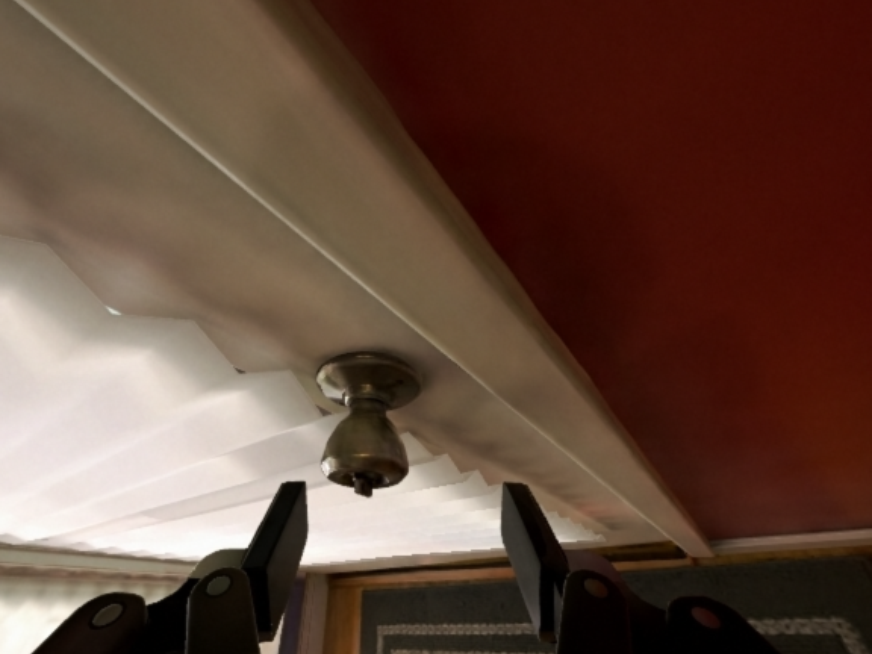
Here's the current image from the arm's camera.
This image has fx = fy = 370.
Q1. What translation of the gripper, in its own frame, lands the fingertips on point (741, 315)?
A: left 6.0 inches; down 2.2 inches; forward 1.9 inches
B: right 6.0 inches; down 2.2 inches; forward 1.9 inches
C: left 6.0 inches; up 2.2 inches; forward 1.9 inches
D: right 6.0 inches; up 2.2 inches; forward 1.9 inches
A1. D: right 6.0 inches; up 2.2 inches; forward 1.9 inches

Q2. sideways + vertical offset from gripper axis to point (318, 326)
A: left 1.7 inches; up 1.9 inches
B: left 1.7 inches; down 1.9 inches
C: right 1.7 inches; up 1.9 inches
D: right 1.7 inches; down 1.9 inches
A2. A: left 1.7 inches; up 1.9 inches

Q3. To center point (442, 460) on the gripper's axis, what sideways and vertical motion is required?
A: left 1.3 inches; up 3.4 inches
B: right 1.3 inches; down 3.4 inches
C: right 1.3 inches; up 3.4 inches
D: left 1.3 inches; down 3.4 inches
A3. B: right 1.3 inches; down 3.4 inches

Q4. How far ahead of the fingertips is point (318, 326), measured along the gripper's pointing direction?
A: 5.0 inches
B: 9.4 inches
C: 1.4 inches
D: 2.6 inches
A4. D: 2.6 inches

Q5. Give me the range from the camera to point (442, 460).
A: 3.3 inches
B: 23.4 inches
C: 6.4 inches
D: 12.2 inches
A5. D: 12.2 inches

